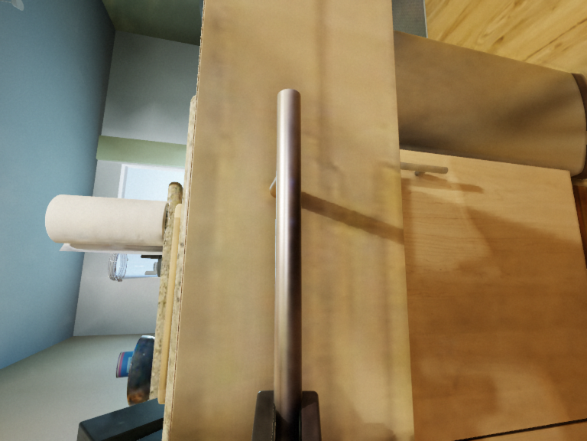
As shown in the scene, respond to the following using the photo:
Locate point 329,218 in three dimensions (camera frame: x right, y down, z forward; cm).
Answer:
(1.9, -0.1, 14.7)

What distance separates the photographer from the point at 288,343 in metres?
0.102

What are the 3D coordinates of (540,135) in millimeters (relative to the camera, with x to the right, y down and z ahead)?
(517, -178, 578)

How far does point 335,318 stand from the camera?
0.457 ft

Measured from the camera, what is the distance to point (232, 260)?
0.434ft

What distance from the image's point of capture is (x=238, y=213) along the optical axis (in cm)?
13.6

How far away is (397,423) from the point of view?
0.139 metres

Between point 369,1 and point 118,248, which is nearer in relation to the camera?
point 369,1

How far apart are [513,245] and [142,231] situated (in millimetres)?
868

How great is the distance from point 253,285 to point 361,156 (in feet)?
0.304

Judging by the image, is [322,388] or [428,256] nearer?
[322,388]

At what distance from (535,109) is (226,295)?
750 mm

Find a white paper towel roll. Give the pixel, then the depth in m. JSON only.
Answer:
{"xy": [122, 227], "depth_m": 0.756}

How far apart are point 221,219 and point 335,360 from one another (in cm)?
8.9

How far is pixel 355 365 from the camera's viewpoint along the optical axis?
0.138 meters

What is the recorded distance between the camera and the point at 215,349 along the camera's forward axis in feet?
0.407

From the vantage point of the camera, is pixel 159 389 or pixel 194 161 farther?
pixel 159 389

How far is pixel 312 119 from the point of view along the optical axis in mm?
154
